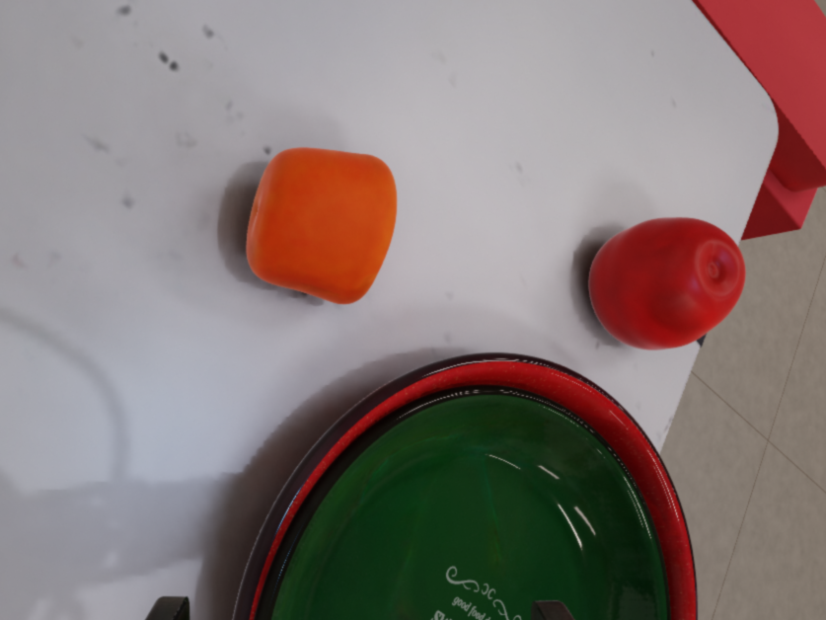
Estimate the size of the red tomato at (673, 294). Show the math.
Actual size ≈ 6.8 cm
Edges: (638, 223), (696, 339)
Apparent size = √((696 − 638)² + (339 − 223)²) = 130 px
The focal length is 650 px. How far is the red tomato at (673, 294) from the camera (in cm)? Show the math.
Depth = focal length × actual size / apparent size = 650 × 6.8 / 130 = 34.0 cm
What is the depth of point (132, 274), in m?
0.263
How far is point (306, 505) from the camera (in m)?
0.245
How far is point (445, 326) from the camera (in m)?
0.328
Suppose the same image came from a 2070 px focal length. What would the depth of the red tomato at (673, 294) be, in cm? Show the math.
Depth = focal length × actual size / apparent size = 2070 × 6.8 / 130 = 108.3 cm
